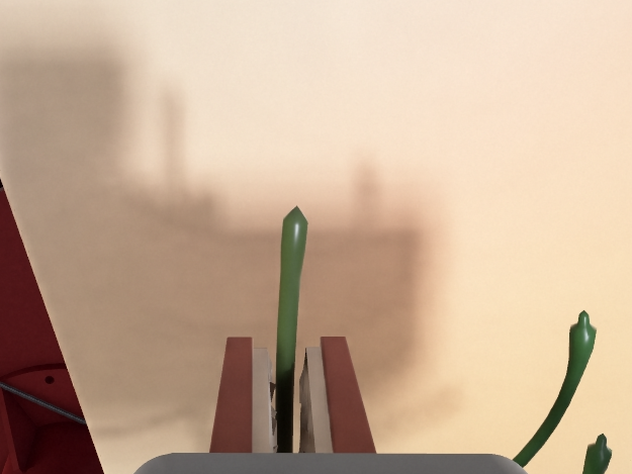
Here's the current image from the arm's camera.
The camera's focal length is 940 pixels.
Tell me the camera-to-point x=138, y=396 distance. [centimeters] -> Around 23.2 cm.
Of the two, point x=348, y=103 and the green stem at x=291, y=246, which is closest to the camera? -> The green stem at x=291, y=246.
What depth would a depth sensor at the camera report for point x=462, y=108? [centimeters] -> Around 20.4 cm.
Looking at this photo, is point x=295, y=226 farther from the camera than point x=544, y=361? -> No.
